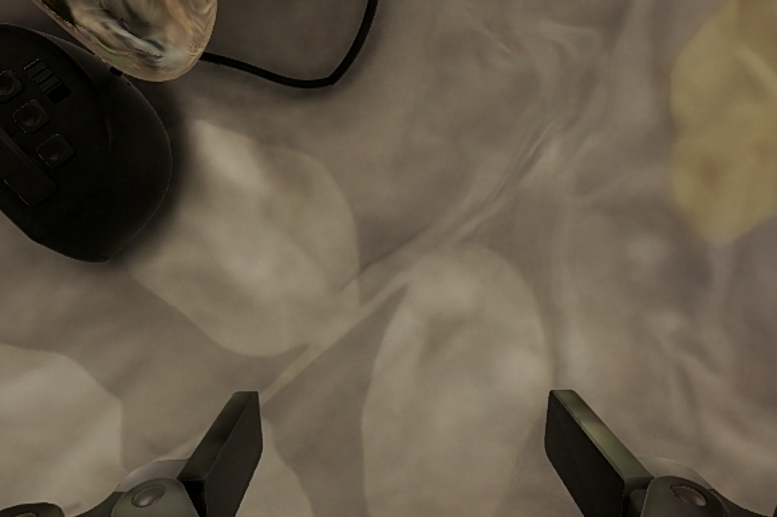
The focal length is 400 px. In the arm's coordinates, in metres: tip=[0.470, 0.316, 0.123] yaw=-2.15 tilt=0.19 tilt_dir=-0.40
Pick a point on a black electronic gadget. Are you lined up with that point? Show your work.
Black electronic gadget: at (87, 158)
Where the gripper would land: (399, 362)
Offset right in the picture ≈ -0.120 m
Offset up in the picture ≈ 0.084 m
Picture right, in the arm's axes = (cos(yaw), sin(yaw)) = (cos(-2.15), sin(-2.15)) = (-0.547, -0.837)
Picture up, in the arm's axes = (-sin(yaw), cos(yaw)) = (0.837, -0.547)
Move = offset right × picture right + offset up × picture up = -0.120 × (-0.547, -0.837) + 0.084 × (0.837, -0.547) = (0.136, 0.054) m
Target = tip + move = (0.470, 0.316) + (0.136, 0.054) = (0.606, 0.370) m
Distance to move = √(0.136² + 0.054²) = 0.146 m
Lined up (within 0.02 m)? 0.146 ≥ 0.02, so no
